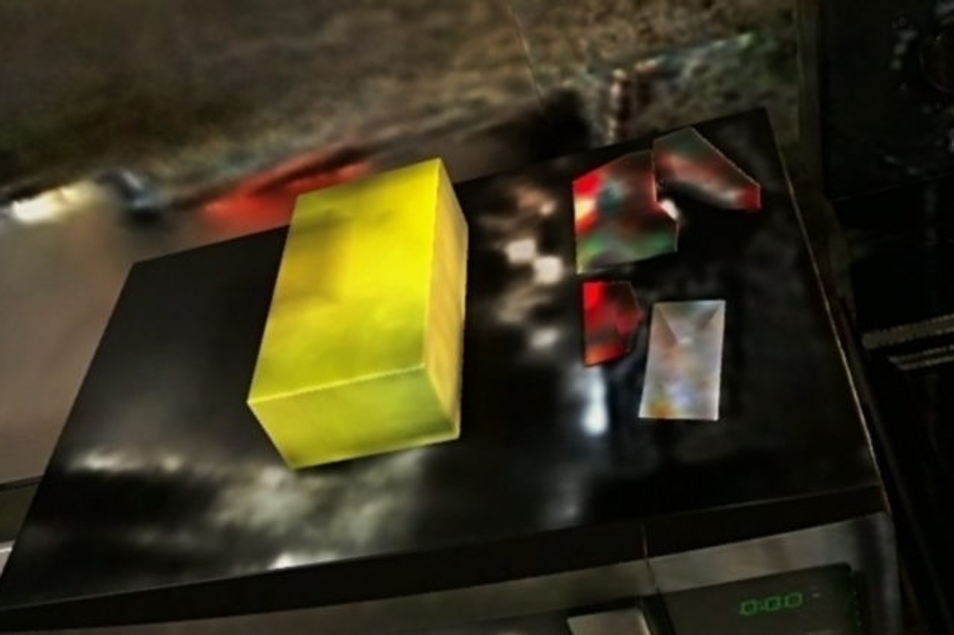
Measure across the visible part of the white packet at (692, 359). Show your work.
True size ≈ 3.5 cm
Edges: (647, 356), (721, 361)
Size in pixels = sqrt((721 - 647)^2 + (361 - 356)^2) = 74 px
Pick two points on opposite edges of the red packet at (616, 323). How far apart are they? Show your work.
True size ≈ 2.7 cm
Edges: (585, 324), (638, 323)
Size in pixels = sqrt((638 - 585)^2 + (324 - 323)^2) = 53 px
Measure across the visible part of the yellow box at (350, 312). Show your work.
True size ≈ 10.4 cm
Edges: (269, 309), (463, 317)
Size in pixels = sqrt((463 - 269)^2 + (317 - 309)^2) = 194 px
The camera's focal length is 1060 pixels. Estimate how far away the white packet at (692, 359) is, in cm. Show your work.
Distance from the camera = focal length * true size / size in pixels = 1060 * 3.5 / 74 = 50.1 cm
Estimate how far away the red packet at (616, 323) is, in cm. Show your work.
Distance from the camera = focal length * true size / size in pixels = 1060 * 2.7 / 53 = 54.0 cm
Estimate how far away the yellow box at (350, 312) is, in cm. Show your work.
Distance from the camera = focal length * true size / size in pixels = 1060 * 10.4 / 194 = 56.8 cm
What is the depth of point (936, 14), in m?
0.61
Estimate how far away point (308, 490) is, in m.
0.54
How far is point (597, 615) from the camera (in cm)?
45.9
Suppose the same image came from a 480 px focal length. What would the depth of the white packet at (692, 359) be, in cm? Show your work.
Distance from the camera = focal length * true size / size in pixels = 480 * 3.5 / 74 = 22.7 cm
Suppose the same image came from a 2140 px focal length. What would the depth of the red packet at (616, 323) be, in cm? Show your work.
Distance from the camera = focal length * true size / size in pixels = 2140 * 2.7 / 53 = 109.0 cm
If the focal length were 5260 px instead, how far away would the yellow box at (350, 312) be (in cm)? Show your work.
Distance from the camera = focal length * true size / size in pixels = 5260 * 10.4 / 194 = 282.0 cm
